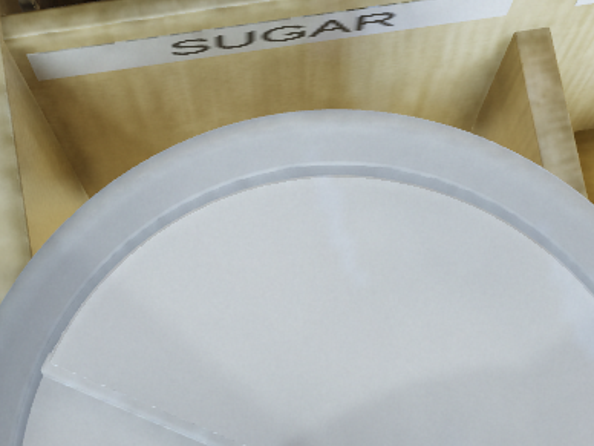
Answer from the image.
| the point at (x=205, y=11) camera depth | 221 mm. |
| estimated depth of the point at (x=391, y=83) | 271 mm. |
| range to the point at (x=117, y=129) | 272 mm. |
| camera depth of the point at (x=463, y=420) | 134 mm. |
| depth of the point at (x=65, y=265) | 138 mm. |
| the point at (x=241, y=310) depth | 137 mm. |
